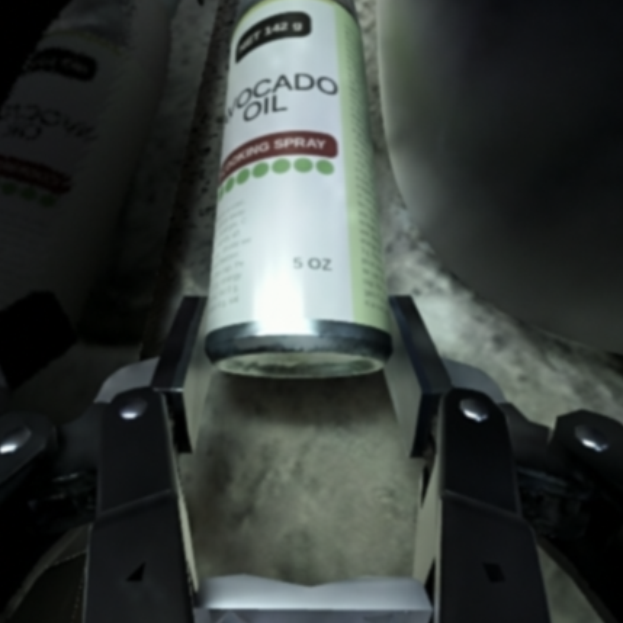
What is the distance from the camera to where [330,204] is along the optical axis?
101 mm

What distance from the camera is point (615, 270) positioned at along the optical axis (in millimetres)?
83

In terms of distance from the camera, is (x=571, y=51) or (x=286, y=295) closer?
(x=571, y=51)

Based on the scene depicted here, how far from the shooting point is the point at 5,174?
0.258ft

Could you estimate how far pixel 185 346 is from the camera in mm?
95

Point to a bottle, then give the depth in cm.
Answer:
(295,174), 10.1 cm

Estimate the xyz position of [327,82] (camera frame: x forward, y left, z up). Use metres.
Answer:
(0.112, -0.005, 0.070)

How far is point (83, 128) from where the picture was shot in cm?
9.8

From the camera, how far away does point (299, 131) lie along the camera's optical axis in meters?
0.105

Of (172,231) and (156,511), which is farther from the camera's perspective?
(172,231)

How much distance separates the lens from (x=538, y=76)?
58 mm

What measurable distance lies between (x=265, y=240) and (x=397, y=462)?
83 mm

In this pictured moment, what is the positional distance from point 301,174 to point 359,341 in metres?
0.045

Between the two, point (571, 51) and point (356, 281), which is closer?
point (571, 51)

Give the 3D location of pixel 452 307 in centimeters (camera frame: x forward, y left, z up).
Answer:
(14.3, -4.8, 0.3)

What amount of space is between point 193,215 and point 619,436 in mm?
156

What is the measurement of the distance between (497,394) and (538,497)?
0.063ft

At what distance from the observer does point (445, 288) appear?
0.145 meters
